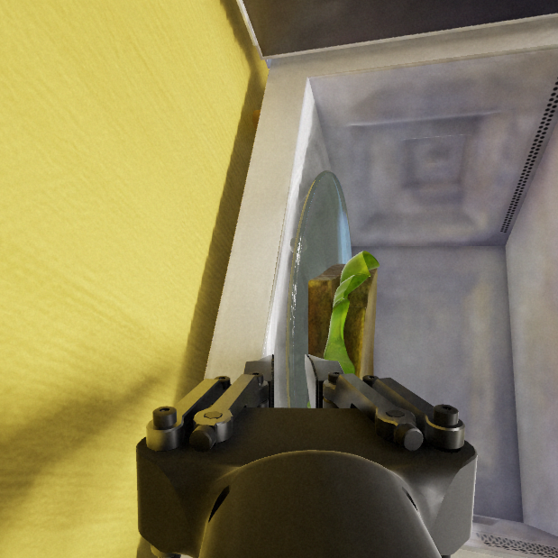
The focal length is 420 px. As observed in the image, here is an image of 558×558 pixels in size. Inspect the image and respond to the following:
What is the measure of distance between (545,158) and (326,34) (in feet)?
0.648

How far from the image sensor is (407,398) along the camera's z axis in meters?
0.132

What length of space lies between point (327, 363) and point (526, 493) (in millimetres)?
296

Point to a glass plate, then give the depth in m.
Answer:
(319, 238), 0.334 m

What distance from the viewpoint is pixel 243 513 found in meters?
0.076

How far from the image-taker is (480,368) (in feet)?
1.435

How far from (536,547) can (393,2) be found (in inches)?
12.12

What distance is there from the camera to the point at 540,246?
34.6cm

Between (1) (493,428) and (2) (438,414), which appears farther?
(1) (493,428)

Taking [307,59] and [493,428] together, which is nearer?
[307,59]

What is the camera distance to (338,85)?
310 millimetres

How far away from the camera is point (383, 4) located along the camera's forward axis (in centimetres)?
26.6

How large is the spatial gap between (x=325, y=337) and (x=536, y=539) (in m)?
0.169

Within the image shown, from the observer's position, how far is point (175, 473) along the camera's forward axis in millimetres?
104

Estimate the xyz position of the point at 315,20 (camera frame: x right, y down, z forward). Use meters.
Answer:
(0.024, -0.171, 0.282)

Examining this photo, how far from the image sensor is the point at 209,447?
111mm

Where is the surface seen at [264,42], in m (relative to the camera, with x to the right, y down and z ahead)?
(-0.010, -0.168, 0.303)

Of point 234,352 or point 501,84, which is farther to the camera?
point 501,84
